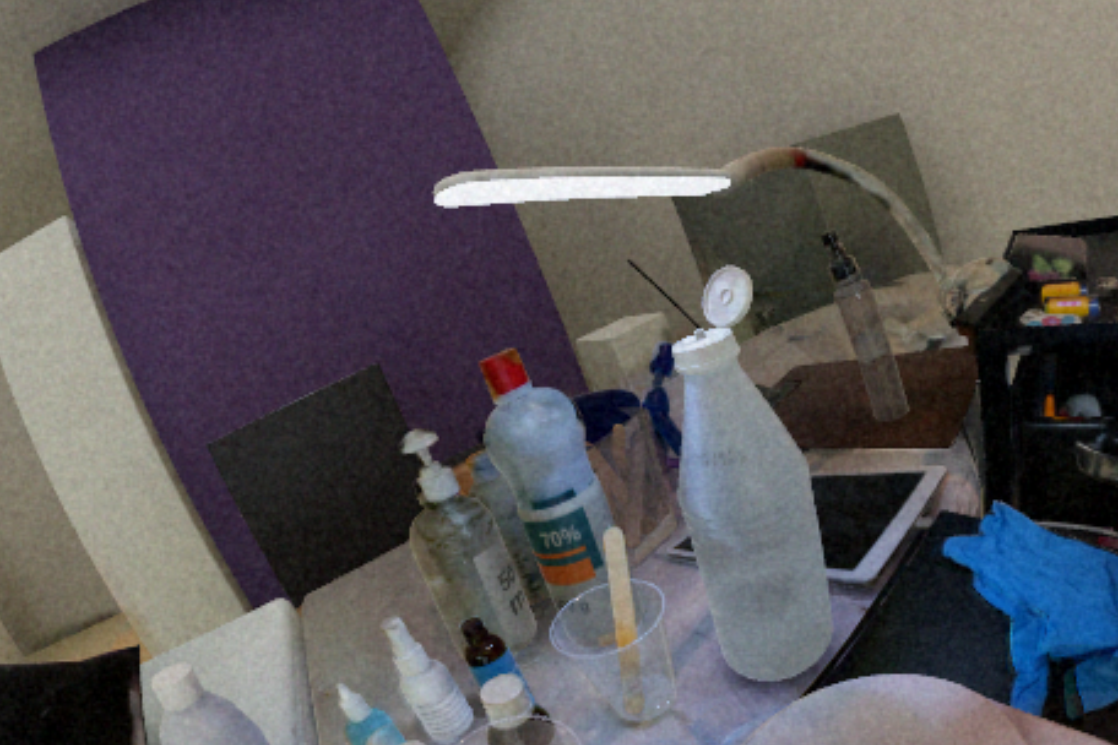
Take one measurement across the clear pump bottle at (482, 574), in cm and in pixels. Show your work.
Physical size ≈ 7.6 cm
Opposite edges: (432, 595), (512, 562)
Apparent size = √((512 - 432)² + (595 - 562)²) = 87 px
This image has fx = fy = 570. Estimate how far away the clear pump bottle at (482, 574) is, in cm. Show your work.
Depth = focal length × physical size / apparent size = 570 × 7.6 / 87 = 49.8 cm
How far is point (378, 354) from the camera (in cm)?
194.1
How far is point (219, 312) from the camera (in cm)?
175.9
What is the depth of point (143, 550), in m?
1.66
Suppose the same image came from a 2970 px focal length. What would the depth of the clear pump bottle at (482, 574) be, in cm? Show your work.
Depth = focal length × physical size / apparent size = 2970 × 7.6 / 87 = 259.4 cm
